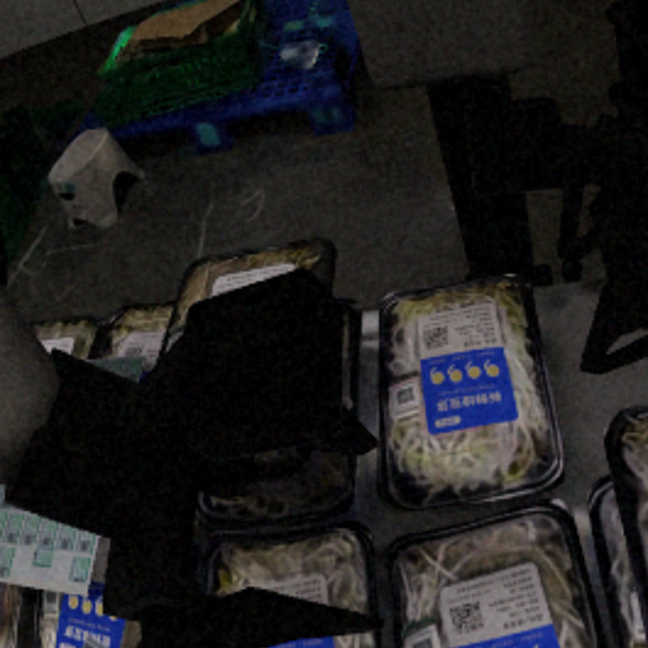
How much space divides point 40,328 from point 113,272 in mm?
1419

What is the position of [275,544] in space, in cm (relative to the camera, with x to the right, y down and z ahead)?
(-3.7, 15.0, 44.7)

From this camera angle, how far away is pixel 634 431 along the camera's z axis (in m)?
0.31

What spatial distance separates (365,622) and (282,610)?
49 millimetres

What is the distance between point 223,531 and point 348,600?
0.346 ft

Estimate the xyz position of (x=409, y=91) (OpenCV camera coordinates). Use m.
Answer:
(0.266, -0.755, 2.087)

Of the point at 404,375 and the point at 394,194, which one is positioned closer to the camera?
the point at 404,375

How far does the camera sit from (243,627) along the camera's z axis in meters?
0.20

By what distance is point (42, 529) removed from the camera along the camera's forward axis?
473mm

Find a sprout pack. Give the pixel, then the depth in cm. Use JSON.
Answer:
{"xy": [478, 336], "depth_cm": 47.0}

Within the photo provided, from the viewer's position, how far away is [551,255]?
151.5 cm

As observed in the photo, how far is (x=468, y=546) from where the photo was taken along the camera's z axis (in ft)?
1.28

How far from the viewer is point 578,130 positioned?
0.26 metres

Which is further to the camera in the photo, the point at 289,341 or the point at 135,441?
the point at 135,441

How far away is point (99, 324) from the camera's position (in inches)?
24.10

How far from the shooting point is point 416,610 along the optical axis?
381 millimetres

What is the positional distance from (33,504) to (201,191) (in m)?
1.97

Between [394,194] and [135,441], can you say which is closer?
[135,441]
